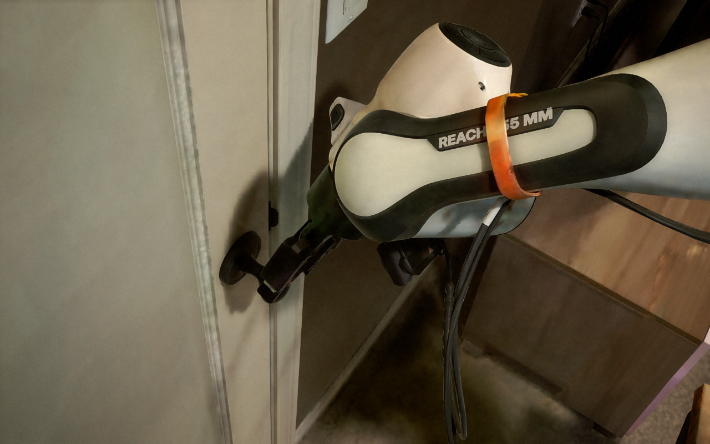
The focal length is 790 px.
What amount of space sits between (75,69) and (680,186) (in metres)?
0.388

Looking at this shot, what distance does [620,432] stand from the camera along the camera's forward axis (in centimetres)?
169.0

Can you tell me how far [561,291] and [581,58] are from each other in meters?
1.140

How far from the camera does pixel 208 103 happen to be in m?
0.658

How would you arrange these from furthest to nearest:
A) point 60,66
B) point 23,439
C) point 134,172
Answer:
point 23,439 → point 134,172 → point 60,66

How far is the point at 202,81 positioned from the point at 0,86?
7.50 inches

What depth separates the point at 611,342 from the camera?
1.519m

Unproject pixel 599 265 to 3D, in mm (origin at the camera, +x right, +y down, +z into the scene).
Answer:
(449, 80, 1451)

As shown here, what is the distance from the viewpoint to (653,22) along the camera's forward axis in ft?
6.139

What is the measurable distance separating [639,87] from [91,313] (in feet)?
1.589

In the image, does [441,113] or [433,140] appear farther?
[441,113]

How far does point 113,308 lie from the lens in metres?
0.723

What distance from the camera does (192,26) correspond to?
58.3 centimetres

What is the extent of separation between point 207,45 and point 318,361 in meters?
0.969

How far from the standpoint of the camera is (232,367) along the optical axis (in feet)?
3.484

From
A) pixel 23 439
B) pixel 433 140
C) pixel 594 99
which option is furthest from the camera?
pixel 23 439

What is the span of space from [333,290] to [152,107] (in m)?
0.751

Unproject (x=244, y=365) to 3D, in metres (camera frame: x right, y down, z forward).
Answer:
(-0.154, 0.200, 1.105)

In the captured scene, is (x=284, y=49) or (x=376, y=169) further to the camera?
(x=284, y=49)

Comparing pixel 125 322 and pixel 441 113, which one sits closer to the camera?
pixel 441 113

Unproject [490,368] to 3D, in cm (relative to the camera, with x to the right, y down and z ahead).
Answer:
(31.0, 33.5, 181.7)

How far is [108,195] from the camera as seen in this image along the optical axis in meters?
0.622

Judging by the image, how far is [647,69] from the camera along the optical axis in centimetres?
47.3
